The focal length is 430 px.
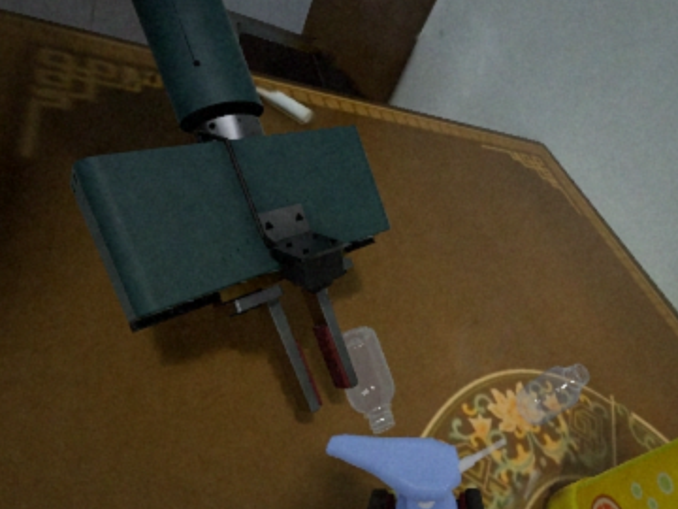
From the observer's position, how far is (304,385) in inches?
9.93

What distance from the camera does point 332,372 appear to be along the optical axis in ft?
0.90

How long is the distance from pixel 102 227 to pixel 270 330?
3.78 inches

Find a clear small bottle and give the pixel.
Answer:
(565, 387)

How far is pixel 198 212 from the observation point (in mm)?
229

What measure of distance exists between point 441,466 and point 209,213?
0.17 meters

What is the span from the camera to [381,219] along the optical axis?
0.926 ft

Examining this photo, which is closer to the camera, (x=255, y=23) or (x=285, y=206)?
(x=285, y=206)

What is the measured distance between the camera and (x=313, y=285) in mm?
222

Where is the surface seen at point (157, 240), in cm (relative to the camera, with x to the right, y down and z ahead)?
(-7.9, -0.8, 21.9)

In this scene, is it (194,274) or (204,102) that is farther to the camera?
(204,102)

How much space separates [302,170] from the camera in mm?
260

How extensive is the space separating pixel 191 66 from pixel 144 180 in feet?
0.23

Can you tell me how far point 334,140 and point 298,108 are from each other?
287mm

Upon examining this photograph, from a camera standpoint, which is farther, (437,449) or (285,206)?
(285,206)

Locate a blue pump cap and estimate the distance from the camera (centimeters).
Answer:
[432,492], 11.6 centimeters

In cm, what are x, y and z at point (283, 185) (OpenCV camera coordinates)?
(-2.8, -4.1, 25.3)

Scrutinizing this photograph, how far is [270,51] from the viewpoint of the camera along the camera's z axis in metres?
1.27

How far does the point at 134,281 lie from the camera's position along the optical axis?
0.21 metres
